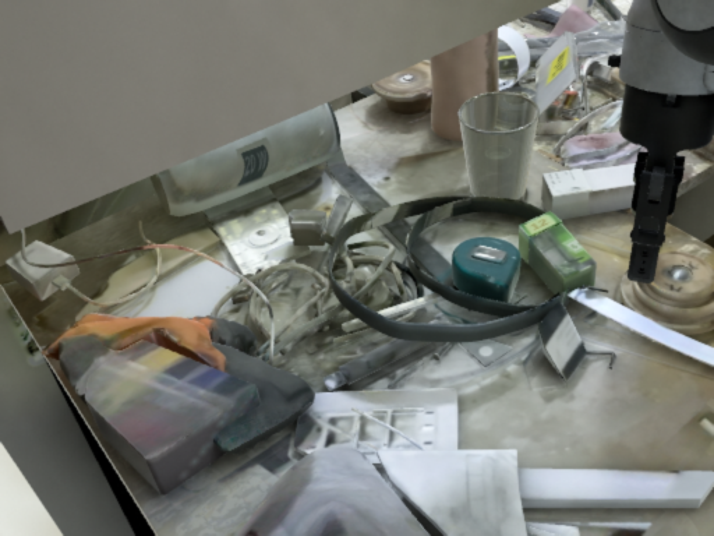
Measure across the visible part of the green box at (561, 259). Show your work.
True size ≈ 4.7 cm
Opposite edges: (541, 277), (580, 244)
Apparent size = √((580 − 541)² + (277 − 244)²) = 51 px
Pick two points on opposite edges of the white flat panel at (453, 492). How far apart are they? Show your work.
True size ≈ 8.5 cm
Opposite edges: (398, 492), (518, 492)
Apparent size = 518 − 398 = 120 px
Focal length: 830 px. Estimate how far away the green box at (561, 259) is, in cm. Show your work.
Distance = focal length × true size ÷ apparent size = 830 × 4.7 ÷ 51 = 76.5 cm
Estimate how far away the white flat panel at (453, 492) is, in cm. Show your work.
Distance = focal length × true size ÷ apparent size = 830 × 8.5 ÷ 120 = 58.8 cm
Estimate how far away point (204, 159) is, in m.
0.856
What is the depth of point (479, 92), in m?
0.939
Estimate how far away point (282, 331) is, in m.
0.734
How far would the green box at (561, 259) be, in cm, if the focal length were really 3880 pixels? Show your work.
Distance = focal length × true size ÷ apparent size = 3880 × 4.7 ÷ 51 = 357.6 cm
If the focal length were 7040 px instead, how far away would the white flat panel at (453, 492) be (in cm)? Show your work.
Distance = focal length × true size ÷ apparent size = 7040 × 8.5 ÷ 120 = 498.7 cm
